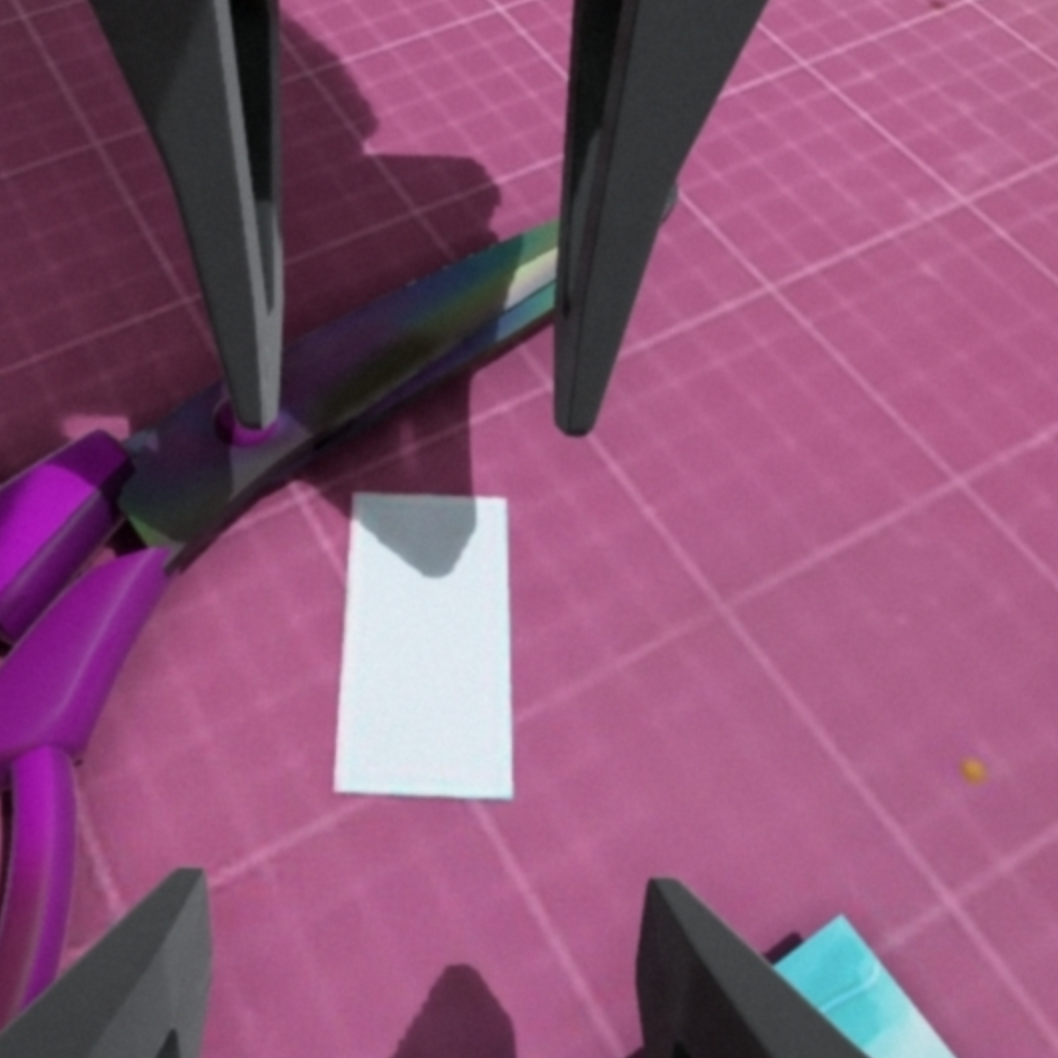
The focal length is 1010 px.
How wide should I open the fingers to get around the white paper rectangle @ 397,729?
Around 2.5 centimeters, I'd say.
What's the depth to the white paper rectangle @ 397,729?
About 14.8 centimeters.
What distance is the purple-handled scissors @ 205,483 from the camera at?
Maybe 16.0 centimeters.
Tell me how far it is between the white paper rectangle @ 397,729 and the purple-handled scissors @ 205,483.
I'd say 4.9 centimeters.
